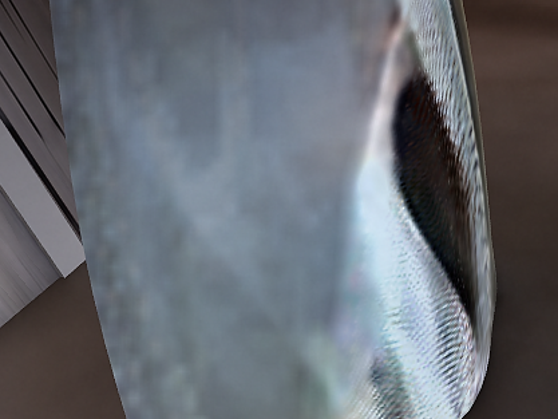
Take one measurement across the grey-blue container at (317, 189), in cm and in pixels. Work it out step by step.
Real span: about 33.4 cm
Edges: (79, 220), (485, 169)
Apparent span = sqrt((485 - 79)^2 + (220 - 169)^2) = 409 px
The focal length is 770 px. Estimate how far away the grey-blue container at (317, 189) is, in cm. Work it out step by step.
Depth = focal length * real span / apparent span = 770 * 33.4 / 409 = 62.9 cm
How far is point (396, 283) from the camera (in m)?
0.606
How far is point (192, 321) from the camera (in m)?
0.606
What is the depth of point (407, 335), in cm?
61.9
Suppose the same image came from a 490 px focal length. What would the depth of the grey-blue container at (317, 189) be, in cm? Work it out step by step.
Depth = focal length * real span / apparent span = 490 * 33.4 / 409 = 40.0 cm
